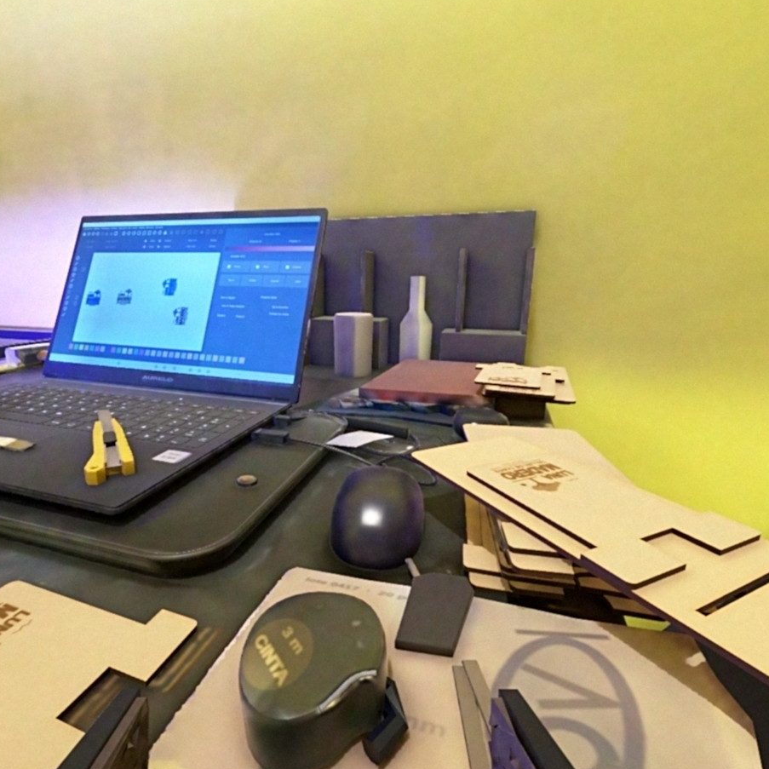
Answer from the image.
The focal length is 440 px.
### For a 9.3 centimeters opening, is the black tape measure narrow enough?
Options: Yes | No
Yes

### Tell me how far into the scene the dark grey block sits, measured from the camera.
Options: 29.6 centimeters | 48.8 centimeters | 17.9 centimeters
17.9 centimeters

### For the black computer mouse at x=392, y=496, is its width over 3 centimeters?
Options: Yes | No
Yes

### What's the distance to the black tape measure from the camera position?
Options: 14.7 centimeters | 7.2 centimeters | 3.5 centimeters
14.7 centimeters

